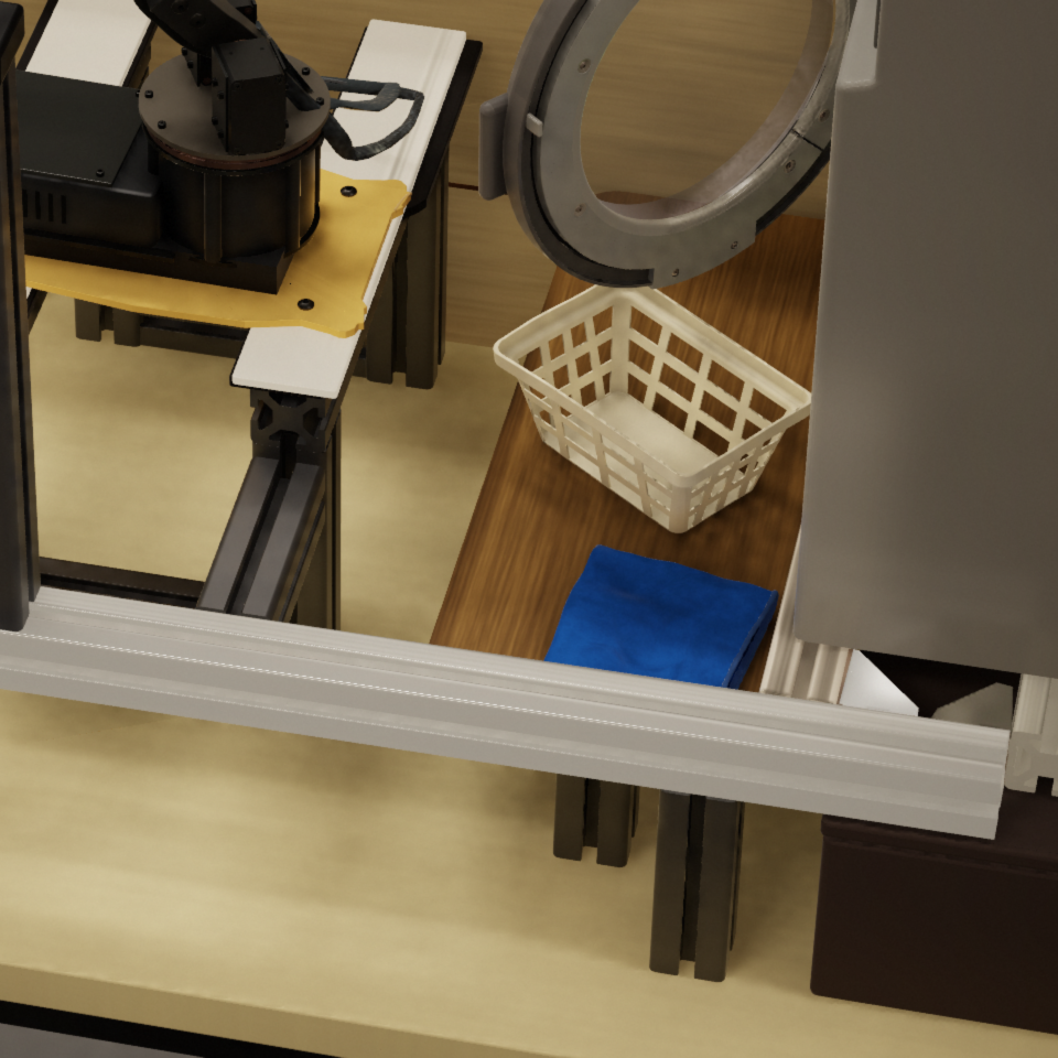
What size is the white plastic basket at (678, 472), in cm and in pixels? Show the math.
Actual size ≈ 14.7 cm
Edge pixels: (534, 317), (759, 476)
Size in pixels = √((759 − 534)² + (476 − 317)²) = 276 px
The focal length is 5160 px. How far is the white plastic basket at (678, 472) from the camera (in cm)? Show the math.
Distance from the camera = focal length × actual size / size in pixels = 5160 × 14.7 / 276 = 274.8 cm
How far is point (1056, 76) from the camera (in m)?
2.322
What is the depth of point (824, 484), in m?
2.506
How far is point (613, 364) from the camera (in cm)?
277.4
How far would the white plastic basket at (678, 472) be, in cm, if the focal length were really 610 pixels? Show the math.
Distance from the camera = focal length × actual size / size in pixels = 610 × 14.7 / 276 = 32.5 cm
